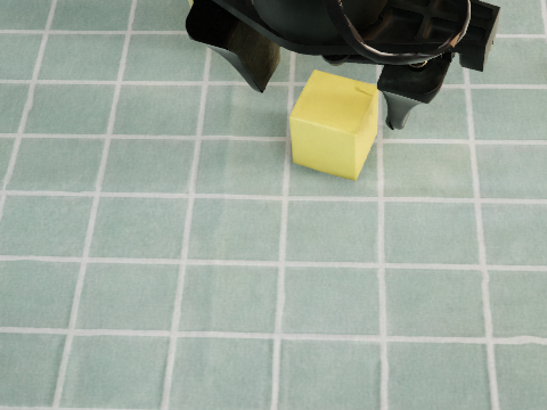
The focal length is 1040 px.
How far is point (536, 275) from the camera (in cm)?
48.2
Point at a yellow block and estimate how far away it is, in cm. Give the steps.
Position in the image: (335, 141)
Endpoints: (320, 170), (346, 77)
Span in pixels = √((346 − 320)² + (170 − 77)²) = 97 px
True span ≈ 4.8 cm
Depth = focal length × true span / span in pixels = 1040 × 4.8 / 97 = 51.5 cm
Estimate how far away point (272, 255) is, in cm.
49.3
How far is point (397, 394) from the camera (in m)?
0.447
